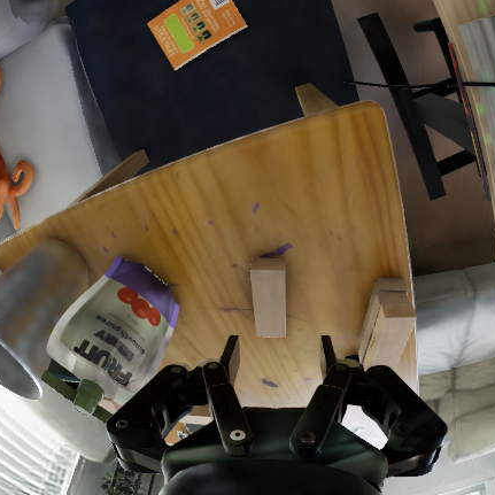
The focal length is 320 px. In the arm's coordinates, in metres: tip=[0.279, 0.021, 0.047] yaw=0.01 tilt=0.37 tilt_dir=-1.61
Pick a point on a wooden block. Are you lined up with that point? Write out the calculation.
Wooden block: pixel (273, 318)
Going straight down, the gripper lands at: (281, 297)
Error right in the picture ≈ -0.007 m
Error up in the picture ≈ -0.023 m
Picture right, in the arm's axes = (cos(yaw), sin(yaw)) = (cos(0.01), sin(0.01)) = (1.000, 0.010)
Picture up, in the arm's axes = (-sin(yaw), cos(yaw)) = (-0.010, 1.000)
Move = error right * picture right + error up * picture up = -0.007 * (1.000, 0.010) + (-0.023) * (-0.010, 1.000) = (-0.007, -0.023) m
Goal = tip + move = (0.279, 0.021) + (-0.007, -0.023) = (0.272, -0.002) m
Length of the move = sqrt((-0.007)^2 + (-0.023)^2) = 0.024 m
Lined up (within 0.02 m)? 0.024 >= 0.02, so no
